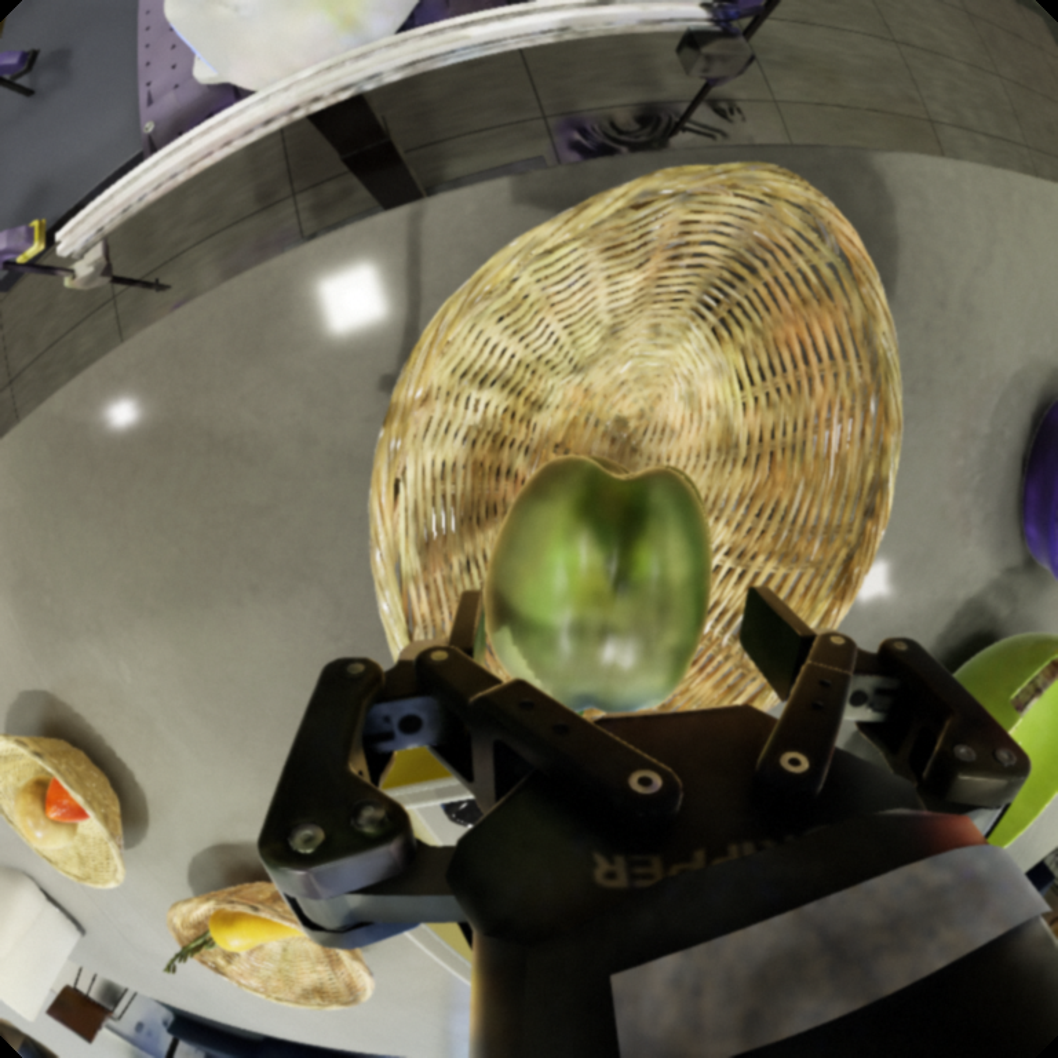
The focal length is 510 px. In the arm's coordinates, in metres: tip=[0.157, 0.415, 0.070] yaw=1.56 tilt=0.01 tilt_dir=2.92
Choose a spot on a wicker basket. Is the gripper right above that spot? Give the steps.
Wicker basket: at (593, 398)
Going straight down, the gripper lands at: (596, 555)
Error right in the image ≈ -0.004 m
Error up in the image ≈ 0.064 m
Image right, in the arm's axes = (cos(yaw), sin(yaw)) = (cos(1.56), sin(1.56)) = (0.011, 1.000)
Image up, in the arm's axes = (-sin(yaw), cos(yaw)) = (-1.000, 0.011)
Move = error right × image right + error up × image up = -0.004 × (0.011, 1.000) + 0.064 × (-1.000, 0.011) = (-0.064, -0.003) m
Goal = tip + move = (0.157, 0.415) + (-0.064, -0.003) = (0.093, 0.412) m
Length of the move = √((-0.064)² + (-0.003)²) = 0.064 m
Lined up (within 0.02 m)? 0.064 ≥ 0.02, so no
